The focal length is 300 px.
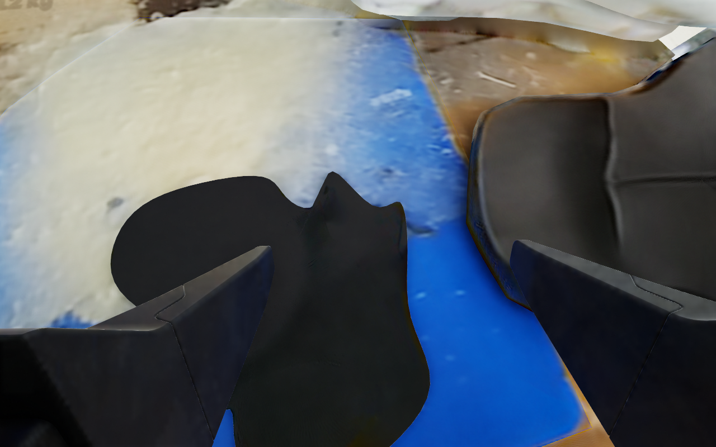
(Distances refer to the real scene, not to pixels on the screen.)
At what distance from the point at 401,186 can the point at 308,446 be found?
0.464 ft

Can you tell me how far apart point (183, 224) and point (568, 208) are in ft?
0.684

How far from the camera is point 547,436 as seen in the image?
0.142 meters

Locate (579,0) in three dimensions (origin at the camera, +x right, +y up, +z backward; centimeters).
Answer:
(12.6, 12.7, -17.2)

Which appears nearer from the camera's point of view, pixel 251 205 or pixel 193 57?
pixel 251 205

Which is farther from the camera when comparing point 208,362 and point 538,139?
point 538,139

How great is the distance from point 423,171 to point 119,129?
0.650 feet

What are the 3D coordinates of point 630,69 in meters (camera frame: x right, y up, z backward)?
(0.183, 0.104, -0.204)

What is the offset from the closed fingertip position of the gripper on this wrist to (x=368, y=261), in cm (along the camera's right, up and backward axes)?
(-0.6, -0.9, -5.6)

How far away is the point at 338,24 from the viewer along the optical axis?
0.722 feet

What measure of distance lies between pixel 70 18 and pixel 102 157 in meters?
0.131

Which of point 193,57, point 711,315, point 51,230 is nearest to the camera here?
point 711,315

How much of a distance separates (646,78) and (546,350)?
20.3cm

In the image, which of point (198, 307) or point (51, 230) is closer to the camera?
point (198, 307)

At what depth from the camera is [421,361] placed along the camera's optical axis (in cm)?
15.2

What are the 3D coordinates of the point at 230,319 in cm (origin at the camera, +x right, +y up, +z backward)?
(-3.4, -2.6, -8.1)

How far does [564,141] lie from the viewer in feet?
0.532

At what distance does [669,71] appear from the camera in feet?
0.556

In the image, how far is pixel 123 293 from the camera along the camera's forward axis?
0.165 meters

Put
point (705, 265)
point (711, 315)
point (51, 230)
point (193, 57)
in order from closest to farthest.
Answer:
point (711, 315)
point (705, 265)
point (51, 230)
point (193, 57)

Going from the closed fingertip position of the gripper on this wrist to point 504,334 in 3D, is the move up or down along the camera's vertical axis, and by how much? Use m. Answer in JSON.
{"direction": "down", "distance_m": 0.045}

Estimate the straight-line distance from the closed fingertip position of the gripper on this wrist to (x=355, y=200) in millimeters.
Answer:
73

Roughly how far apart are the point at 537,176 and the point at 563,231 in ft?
0.102

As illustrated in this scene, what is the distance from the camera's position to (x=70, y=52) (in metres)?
0.219

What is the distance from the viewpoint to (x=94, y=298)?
0.166m

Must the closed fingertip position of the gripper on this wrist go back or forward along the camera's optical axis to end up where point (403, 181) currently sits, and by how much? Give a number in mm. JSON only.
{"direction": "forward", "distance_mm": 71}

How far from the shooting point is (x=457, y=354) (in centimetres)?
15.4
